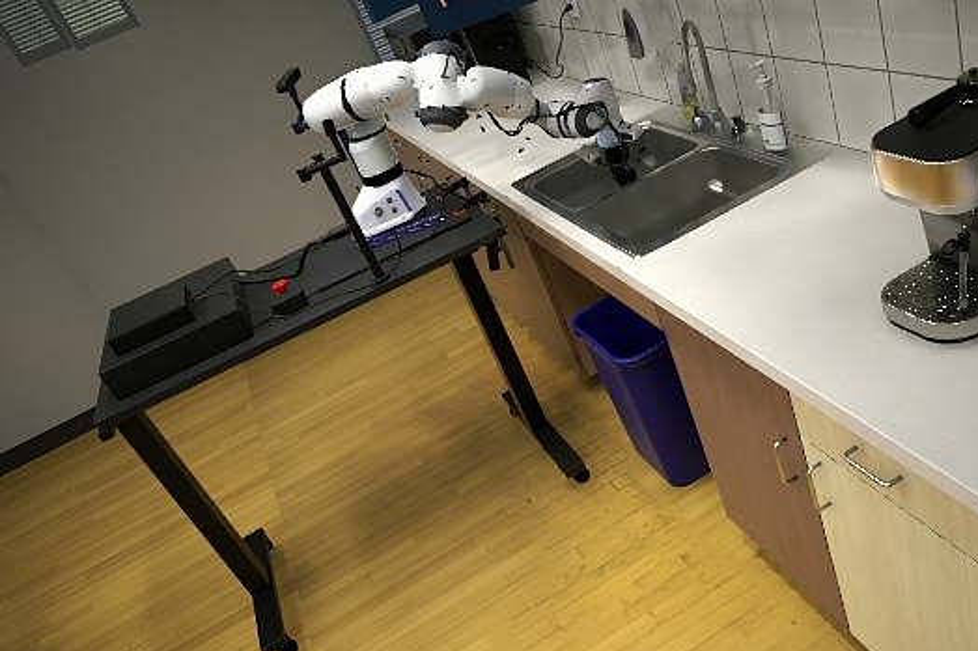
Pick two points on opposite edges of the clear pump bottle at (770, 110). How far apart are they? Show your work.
Actual size ≈ 22.1 cm
Endpoints: (760, 59), (779, 150)
Apparent size = sqrt((779 - 760)^2 + (150 - 59)^2) = 93 px
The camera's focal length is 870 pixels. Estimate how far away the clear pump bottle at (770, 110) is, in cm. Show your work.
Depth = focal length * actual size / apparent size = 870 * 22.1 / 93 = 206.7 cm
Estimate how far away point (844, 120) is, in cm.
200.0
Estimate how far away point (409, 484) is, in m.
3.054
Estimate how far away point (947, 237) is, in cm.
140.5
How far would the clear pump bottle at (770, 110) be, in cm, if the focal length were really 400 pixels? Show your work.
Depth = focal length * actual size / apparent size = 400 * 22.1 / 93 = 95.1 cm
